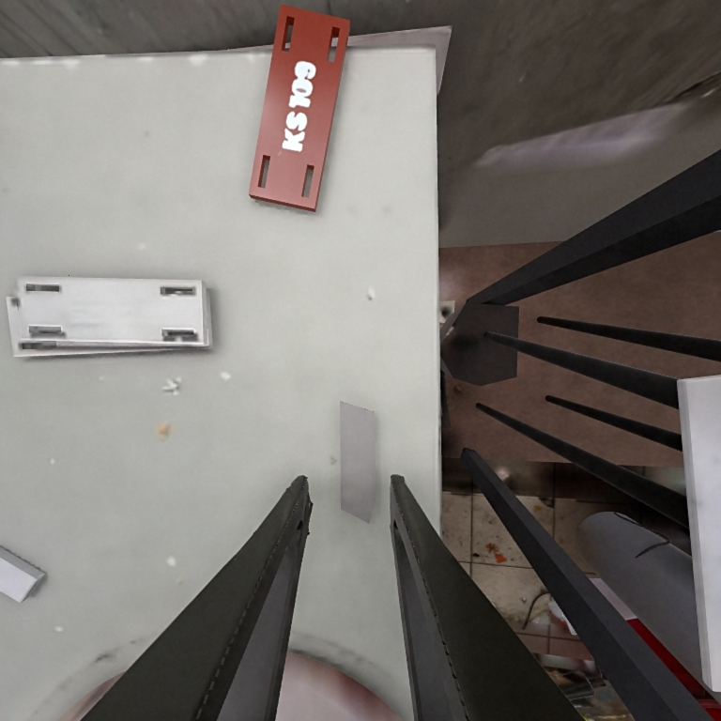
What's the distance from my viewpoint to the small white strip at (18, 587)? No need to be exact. 10 centimeters.
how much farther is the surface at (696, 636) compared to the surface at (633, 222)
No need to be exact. 26 centimeters.
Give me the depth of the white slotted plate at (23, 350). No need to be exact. 9 centimeters.
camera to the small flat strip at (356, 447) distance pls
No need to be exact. 10 centimeters.
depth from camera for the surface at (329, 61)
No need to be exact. 9 centimeters.
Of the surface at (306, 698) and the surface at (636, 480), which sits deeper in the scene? The surface at (636, 480).
